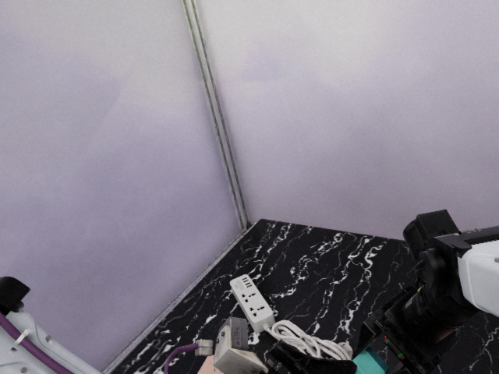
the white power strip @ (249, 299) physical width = 5.2 cm
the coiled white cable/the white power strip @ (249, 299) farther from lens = the white power strip
